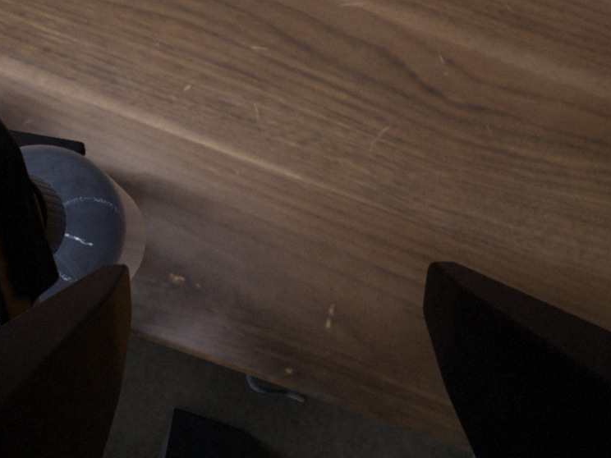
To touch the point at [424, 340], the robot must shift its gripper 9.7 cm to the right, 14.3 cm down and 19.4 cm forward.
